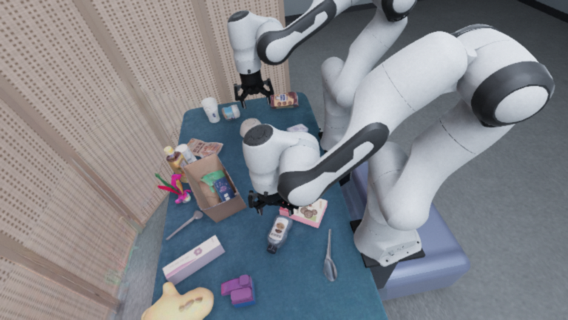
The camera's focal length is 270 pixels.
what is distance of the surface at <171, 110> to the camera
The estimated depth of the surface at <171, 110> from the camera is 1.811 m.
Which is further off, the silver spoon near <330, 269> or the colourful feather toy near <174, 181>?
Given the silver spoon near <330, 269> and the colourful feather toy near <174, 181>, the farther one from the lens is the colourful feather toy.
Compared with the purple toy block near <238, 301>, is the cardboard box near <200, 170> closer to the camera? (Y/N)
N.
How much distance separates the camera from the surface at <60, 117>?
In camera coordinates, the surface at <60, 117> has a depth of 1.287 m.
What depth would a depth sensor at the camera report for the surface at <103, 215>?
In this image, the depth of the surface at <103, 215> is roughly 1.565 m.
